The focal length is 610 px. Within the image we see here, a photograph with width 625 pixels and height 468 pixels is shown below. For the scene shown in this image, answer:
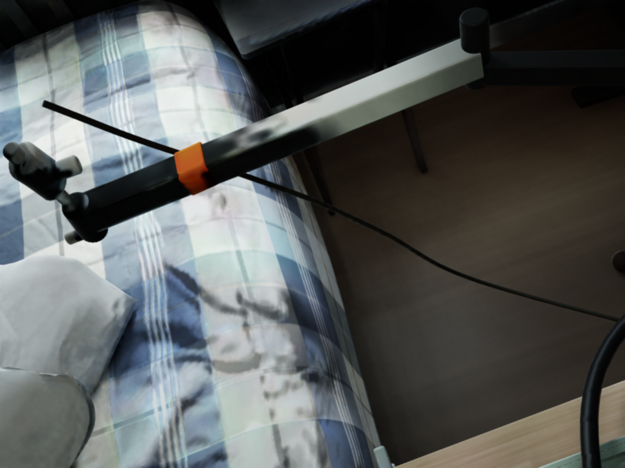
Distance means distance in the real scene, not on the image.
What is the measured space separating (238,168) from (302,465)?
48.4 cm

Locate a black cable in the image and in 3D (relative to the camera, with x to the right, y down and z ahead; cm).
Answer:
[598,372], at (31.8, 15.4, 67.5)

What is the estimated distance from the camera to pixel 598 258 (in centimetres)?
154.3

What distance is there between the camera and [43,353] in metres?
0.871

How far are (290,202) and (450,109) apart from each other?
3.000 ft

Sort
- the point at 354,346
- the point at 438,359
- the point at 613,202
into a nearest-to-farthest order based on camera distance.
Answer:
1. the point at 354,346
2. the point at 438,359
3. the point at 613,202

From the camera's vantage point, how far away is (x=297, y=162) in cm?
198.8

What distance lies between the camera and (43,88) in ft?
4.637

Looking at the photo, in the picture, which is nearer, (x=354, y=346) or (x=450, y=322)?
(x=354, y=346)

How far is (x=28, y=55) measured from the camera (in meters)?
1.474

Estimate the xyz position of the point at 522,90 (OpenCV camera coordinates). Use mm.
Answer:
(662, -454, 1918)

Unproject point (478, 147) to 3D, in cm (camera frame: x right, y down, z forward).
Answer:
(50.1, -26.2, 183.6)

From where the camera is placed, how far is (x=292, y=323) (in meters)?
0.951

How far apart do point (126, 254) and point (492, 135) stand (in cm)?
122.2

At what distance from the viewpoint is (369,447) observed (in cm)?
98.8

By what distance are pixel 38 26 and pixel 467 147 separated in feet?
4.118

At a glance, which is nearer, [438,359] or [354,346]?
[354,346]

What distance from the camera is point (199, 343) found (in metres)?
0.905
